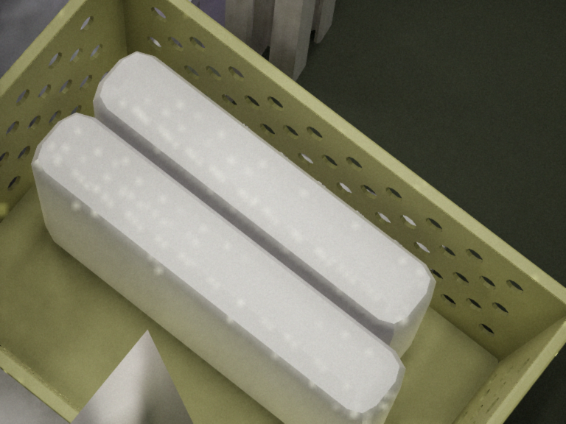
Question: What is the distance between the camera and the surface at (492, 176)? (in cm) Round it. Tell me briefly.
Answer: The depth of the surface at (492, 176) is 109 centimetres.

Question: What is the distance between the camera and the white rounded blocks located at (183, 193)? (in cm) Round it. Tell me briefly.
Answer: The depth of the white rounded blocks located at (183, 193) is 94 centimetres.

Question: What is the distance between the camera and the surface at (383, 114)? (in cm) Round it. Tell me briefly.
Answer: The depth of the surface at (383, 114) is 109 centimetres.

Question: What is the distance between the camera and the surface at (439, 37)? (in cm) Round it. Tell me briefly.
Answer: The depth of the surface at (439, 37) is 111 centimetres.

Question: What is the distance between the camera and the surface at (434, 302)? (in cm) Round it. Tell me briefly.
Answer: The depth of the surface at (434, 302) is 105 centimetres.

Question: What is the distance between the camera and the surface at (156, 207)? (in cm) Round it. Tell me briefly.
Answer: The depth of the surface at (156, 207) is 94 centimetres.

